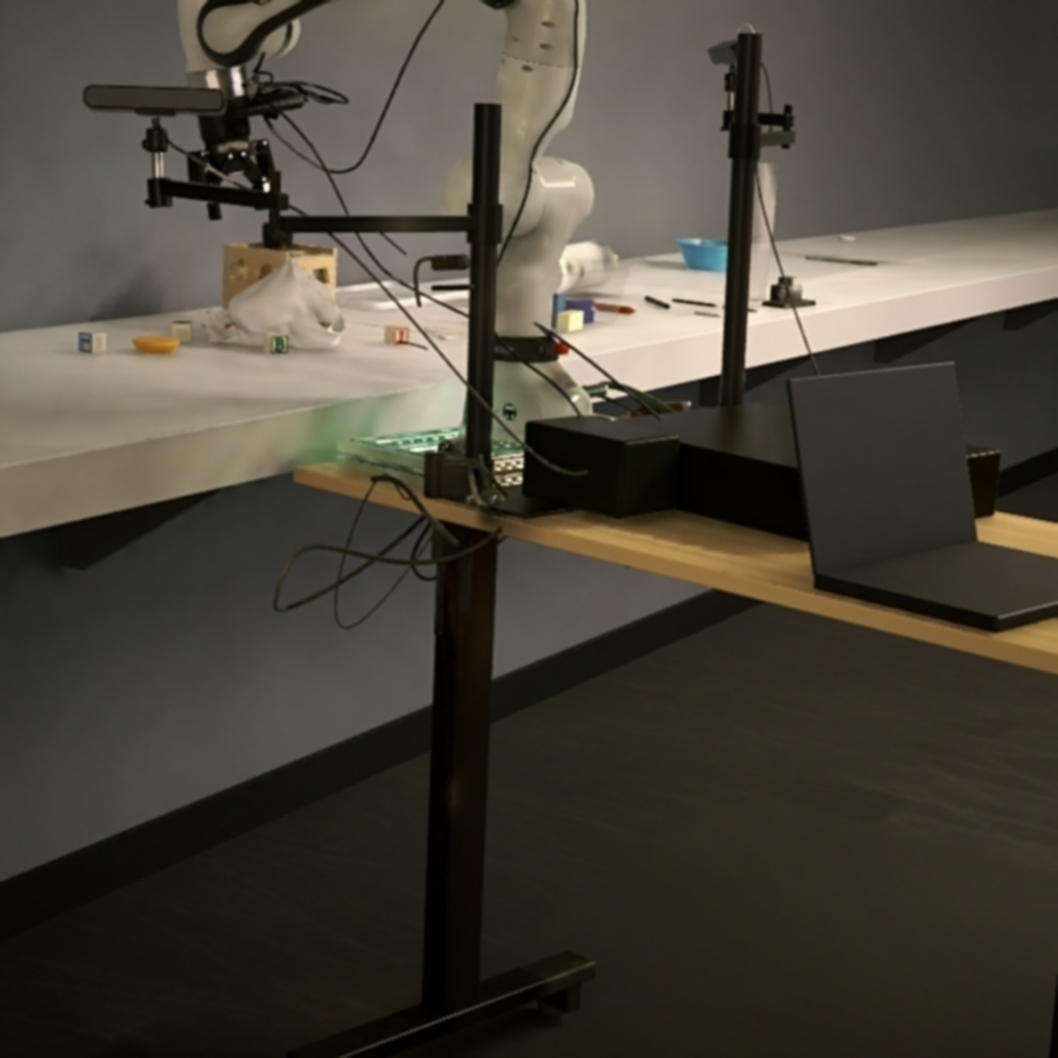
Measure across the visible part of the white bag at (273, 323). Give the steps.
True size ≈ 18.4 cm
Edges: (237, 344), (331, 291)
Size in the image = √((331 - 237)² + (344 - 291)²) = 108 px
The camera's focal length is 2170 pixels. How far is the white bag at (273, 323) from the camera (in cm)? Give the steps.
Depth = focal length · true size / size in the image = 2170 · 18.4 / 108 = 369.7 cm
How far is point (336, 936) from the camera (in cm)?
385.8
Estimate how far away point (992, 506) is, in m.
2.86
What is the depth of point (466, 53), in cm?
458.4
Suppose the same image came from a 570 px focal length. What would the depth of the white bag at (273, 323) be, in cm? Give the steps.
Depth = focal length · true size / size in the image = 570 · 18.4 / 108 = 97.1 cm
